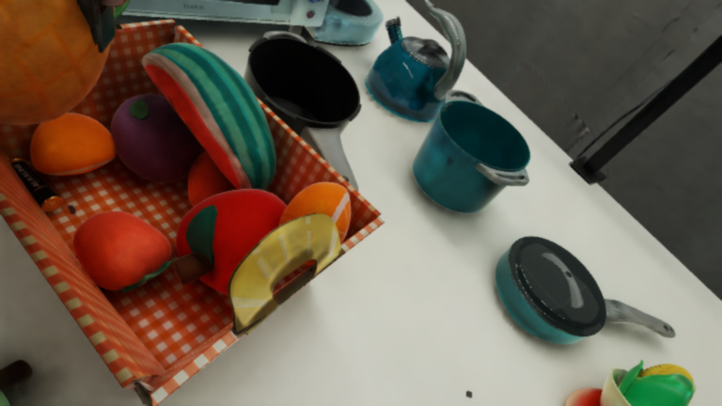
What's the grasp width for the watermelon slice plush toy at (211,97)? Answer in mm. 56
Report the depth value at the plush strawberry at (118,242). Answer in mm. 259
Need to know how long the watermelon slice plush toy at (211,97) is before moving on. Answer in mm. 121
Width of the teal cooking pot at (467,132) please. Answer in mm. 117
